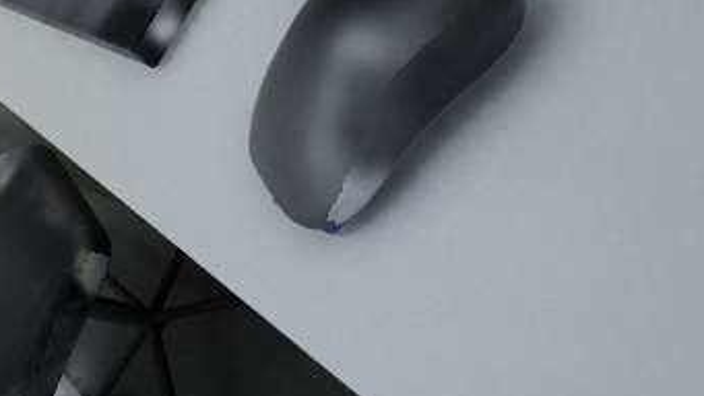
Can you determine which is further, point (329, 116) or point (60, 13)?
point (60, 13)

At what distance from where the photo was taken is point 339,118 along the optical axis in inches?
5.54

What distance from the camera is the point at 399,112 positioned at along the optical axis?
0.140 meters

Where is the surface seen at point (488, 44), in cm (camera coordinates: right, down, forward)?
(3.9, -4.4, 13.8)

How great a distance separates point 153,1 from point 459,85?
0.671 ft

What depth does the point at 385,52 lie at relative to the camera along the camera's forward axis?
0.442 ft

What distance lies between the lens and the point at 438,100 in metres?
0.144

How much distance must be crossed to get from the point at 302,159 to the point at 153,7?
0.177 meters

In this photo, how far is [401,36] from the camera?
0.134 meters

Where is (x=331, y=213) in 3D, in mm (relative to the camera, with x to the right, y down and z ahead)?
(-6, 5, 151)

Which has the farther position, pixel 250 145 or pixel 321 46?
pixel 250 145

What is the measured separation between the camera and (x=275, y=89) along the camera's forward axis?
0.522 ft

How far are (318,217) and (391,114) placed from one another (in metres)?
0.039

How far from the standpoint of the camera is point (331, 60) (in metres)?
0.141

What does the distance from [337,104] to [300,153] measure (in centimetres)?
2.0

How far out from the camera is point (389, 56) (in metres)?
0.135

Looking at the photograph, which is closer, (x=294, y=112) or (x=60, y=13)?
(x=294, y=112)
